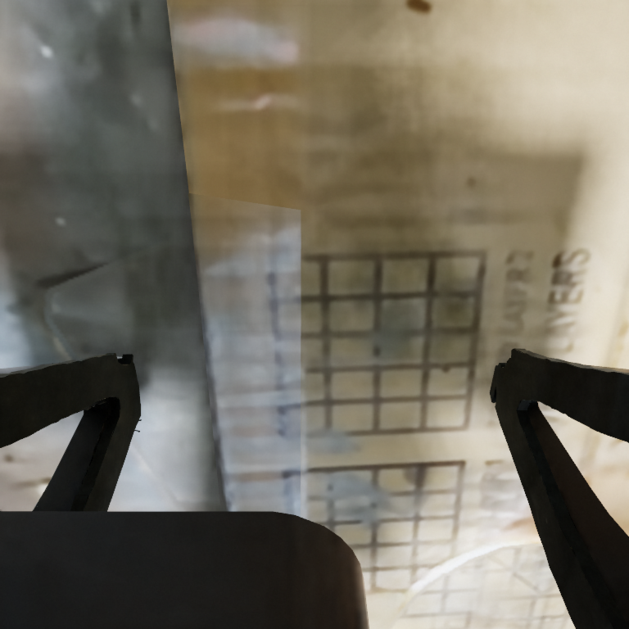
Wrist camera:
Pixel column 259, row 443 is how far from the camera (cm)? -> 12.0 cm
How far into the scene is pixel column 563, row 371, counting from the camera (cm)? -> 7.7 cm
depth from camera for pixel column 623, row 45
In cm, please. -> 9.1 cm
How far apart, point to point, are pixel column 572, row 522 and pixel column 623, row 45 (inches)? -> 3.8 in
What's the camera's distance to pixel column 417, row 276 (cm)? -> 10.6 cm
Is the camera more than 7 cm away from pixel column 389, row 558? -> yes
